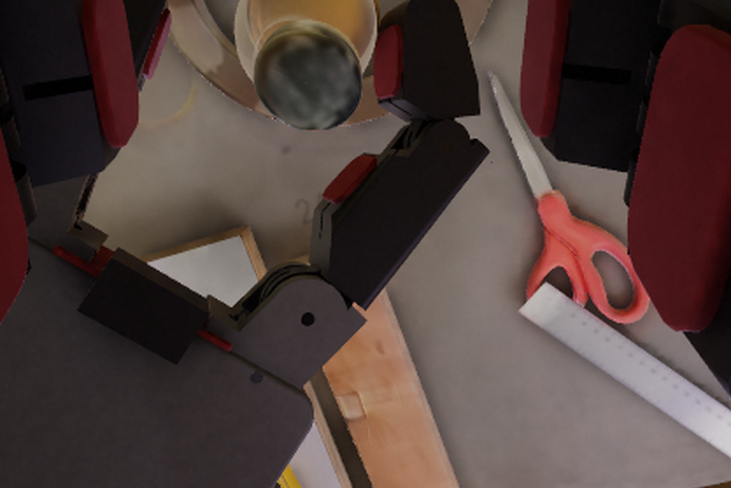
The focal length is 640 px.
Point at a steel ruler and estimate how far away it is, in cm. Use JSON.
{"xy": [610, 357], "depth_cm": 43.6}
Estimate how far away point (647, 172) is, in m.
0.09
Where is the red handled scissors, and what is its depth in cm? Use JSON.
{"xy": [560, 227], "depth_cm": 41.1}
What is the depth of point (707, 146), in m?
0.07
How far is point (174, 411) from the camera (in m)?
0.26
